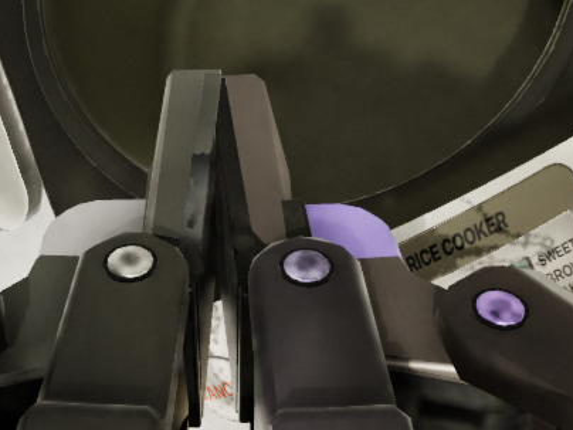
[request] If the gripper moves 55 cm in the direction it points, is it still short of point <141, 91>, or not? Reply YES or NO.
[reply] NO
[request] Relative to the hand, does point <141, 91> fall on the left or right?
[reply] For point <141, 91>, it's left.
